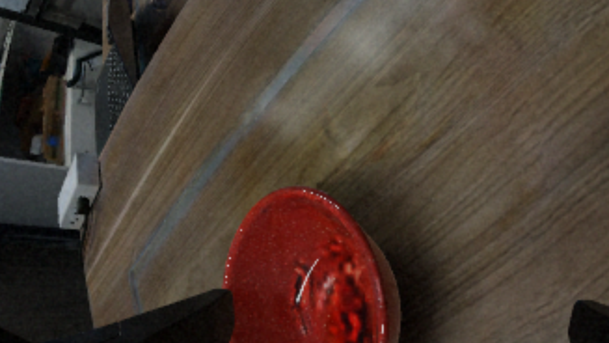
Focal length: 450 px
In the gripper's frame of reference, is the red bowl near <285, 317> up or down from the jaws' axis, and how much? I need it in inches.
down 4.5in
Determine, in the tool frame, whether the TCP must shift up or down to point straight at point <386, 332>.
down
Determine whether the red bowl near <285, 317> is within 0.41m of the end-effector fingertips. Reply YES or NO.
YES
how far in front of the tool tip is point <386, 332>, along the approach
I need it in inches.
4.2in
